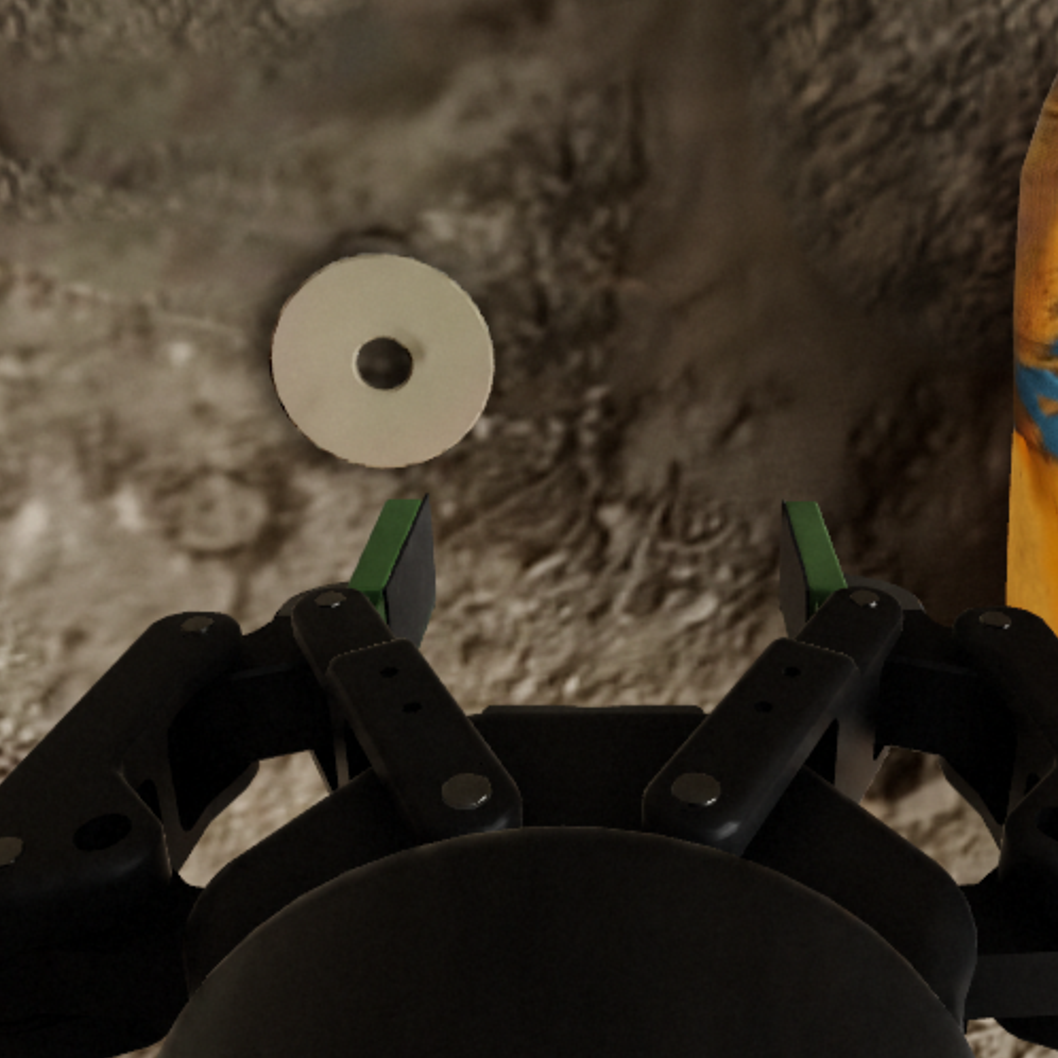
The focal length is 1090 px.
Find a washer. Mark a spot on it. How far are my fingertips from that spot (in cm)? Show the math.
Where the fingertips would meet: at (607, 534), depth: about 22.0 cm
Washer: at (319, 368), depth: about 30.5 cm
Forward = object depth - fingertip depth = 30.5 - 22.0 = 8.5 cm
Right of the fingertips: about -8.3 cm
Down from the fingertips: about -3.8 cm
Total distance = sqrt(forward^2 + right^2 + down^2) = sqrt(8.5^2 + (-8.3)^2 + (-3.8)^2) = 12.5 cm
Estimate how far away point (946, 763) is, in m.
0.167
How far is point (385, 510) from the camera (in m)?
0.203
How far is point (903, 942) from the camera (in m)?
0.108
